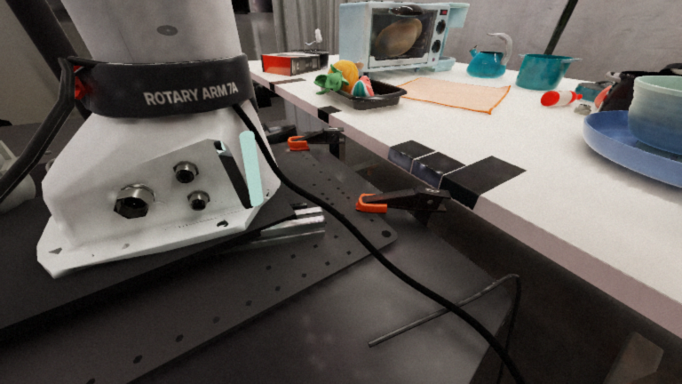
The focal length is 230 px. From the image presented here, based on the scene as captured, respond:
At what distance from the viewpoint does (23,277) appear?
0.181 meters

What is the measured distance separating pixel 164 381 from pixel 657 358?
128.6cm

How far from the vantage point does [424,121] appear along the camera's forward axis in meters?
0.459

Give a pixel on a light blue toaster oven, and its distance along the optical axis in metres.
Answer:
(379, 24), 0.675 metres

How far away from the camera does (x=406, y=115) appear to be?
0.489 meters

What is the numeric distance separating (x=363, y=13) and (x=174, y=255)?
76.2cm

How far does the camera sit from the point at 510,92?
25.42 inches

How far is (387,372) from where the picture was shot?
0.166 m

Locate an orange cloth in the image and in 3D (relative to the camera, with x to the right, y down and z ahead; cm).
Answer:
(447,94), at (28.6, -26.2, 62.0)

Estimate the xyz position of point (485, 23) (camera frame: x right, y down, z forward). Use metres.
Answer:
(0.718, -0.838, 1.146)

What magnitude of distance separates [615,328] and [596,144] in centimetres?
105.0

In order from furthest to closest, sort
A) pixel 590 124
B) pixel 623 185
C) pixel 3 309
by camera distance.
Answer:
pixel 590 124
pixel 623 185
pixel 3 309

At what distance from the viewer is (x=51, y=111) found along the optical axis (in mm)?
140

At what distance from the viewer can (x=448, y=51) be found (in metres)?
1.352

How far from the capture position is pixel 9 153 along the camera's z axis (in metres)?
0.237

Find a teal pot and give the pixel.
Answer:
[540,78]

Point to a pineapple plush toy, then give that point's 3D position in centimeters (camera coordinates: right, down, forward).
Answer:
(344, 74), at (0.7, -28.1, 55.0)

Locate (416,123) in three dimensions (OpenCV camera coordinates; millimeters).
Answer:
(147, -135, 451)

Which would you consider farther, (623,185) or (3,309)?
(623,185)

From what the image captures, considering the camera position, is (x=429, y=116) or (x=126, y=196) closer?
(x=126, y=196)

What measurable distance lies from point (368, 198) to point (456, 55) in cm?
146.3
